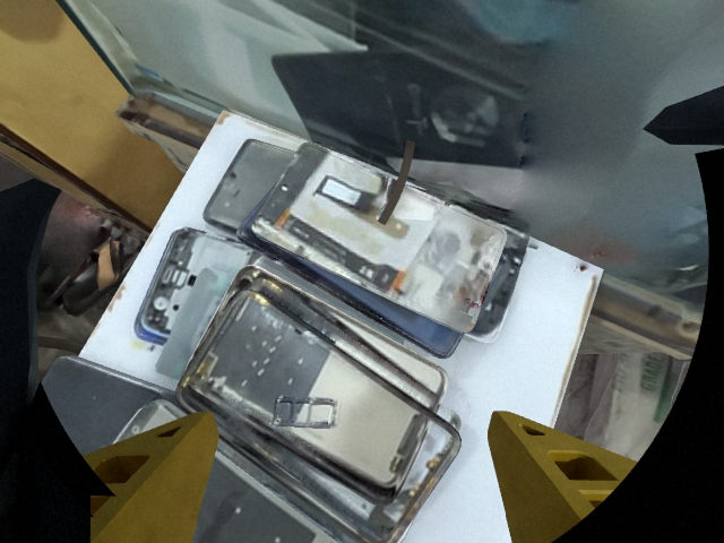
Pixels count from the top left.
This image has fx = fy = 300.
Query: How far is the blue phone at (430, 339) beyond the spot at (157, 487) as seen from the camera? (in inches) Roughly is fine.
Result: 4
Query: Guess how far the spot at (284, 353) is from the lens. (in inches) Roughly is fine.
Result: 7
Query: the camera and the spot at (399, 499) less than 4 inches apart? (yes/no)
Result: no
Query: What distance is the spot at (264, 370) from the camera at? (in inches) Roughly is fine.
Result: 7
Query: Please give distance of the spot at (399, 499) from the blue phone at (430, 339). (in inches) Roughly is fine.
Result: 4
